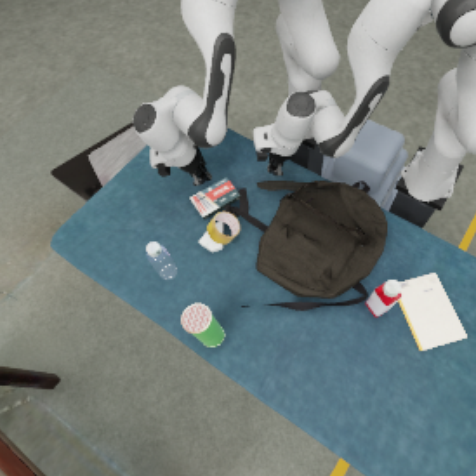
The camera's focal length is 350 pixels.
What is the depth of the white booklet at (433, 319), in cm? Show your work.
Actual size ≈ 20.3 cm
Endpoints: (415, 278), (443, 343)
Size in pixels = sqrt((443 - 415)^2 + (343 - 278)^2) = 71 px
Distance from the camera = focal length * actual size / size in pixels = 350 * 20.3 / 71 = 100.1 cm
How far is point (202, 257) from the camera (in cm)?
111.5
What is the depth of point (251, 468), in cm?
152.9
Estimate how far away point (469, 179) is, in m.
2.19
